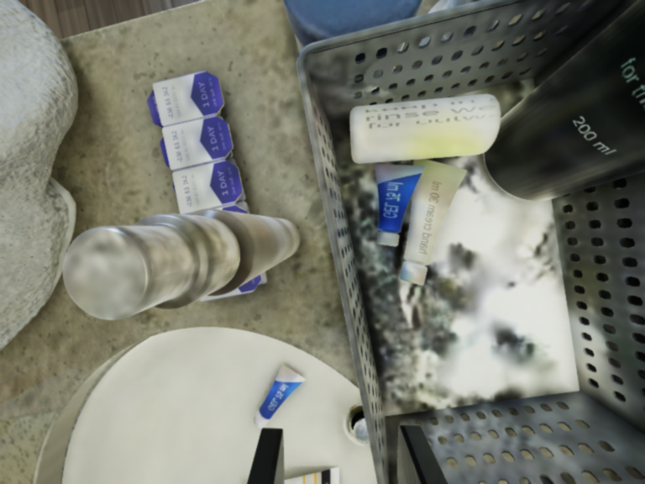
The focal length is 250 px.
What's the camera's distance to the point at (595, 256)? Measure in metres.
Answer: 0.140 meters
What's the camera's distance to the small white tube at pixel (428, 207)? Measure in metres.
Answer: 0.151 meters
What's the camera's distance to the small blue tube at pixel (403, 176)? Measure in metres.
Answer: 0.154 meters
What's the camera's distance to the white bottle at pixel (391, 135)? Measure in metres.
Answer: 0.133 meters
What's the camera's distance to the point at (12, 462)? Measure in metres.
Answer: 0.199 meters
